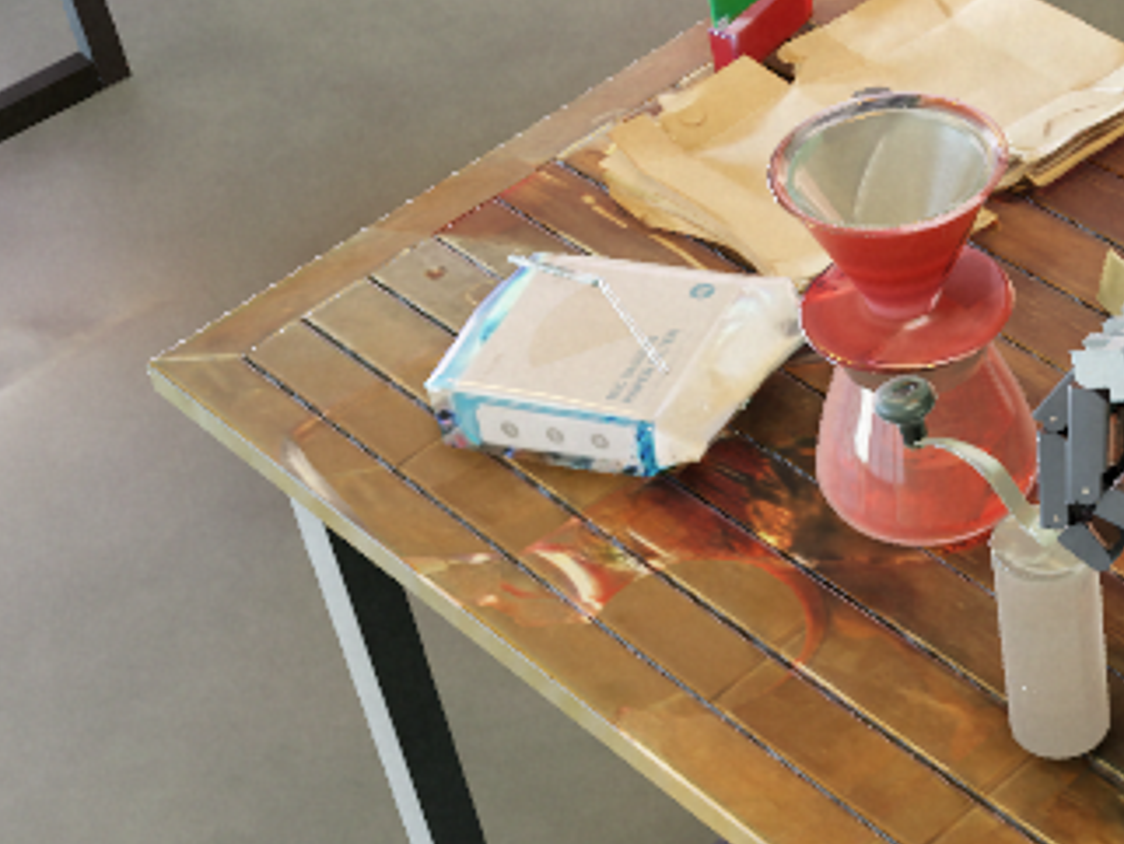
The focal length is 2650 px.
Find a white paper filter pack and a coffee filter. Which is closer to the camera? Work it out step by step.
White paper filter pack: at (512, 351), depth: about 151.0 cm
Coffee filter: at (891, 180), depth: about 134.6 cm
Compare the depths: 134.6 < 151.0
Closer to the camera: coffee filter
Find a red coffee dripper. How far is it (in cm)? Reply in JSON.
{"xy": [929, 288], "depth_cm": 132.6}
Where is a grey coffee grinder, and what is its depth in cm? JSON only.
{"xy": [1045, 583], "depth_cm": 120.9}
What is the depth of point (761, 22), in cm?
175.4
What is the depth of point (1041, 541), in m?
1.215
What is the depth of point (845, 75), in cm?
172.1
